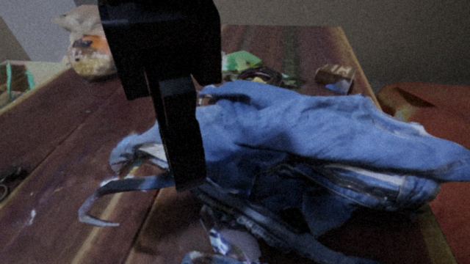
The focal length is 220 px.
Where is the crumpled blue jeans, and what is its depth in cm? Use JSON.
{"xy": [316, 181], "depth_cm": 28.6}
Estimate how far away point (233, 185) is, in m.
0.262
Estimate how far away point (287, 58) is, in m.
0.620
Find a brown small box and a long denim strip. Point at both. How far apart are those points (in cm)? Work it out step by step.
Brown small box: at (335, 73), depth ≈ 46.8 cm
Long denim strip: at (212, 196), depth ≈ 26.6 cm
Difference across the image ≈ 30.9 cm
Depth difference = 46.8 - 26.6 = 20.2 cm
Total distance = √(difference across the image² + depth difference²) = √(30.9² + 20.2²) = 36.9 cm
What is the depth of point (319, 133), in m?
0.298
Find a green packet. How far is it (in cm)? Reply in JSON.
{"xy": [236, 65], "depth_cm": 55.7}
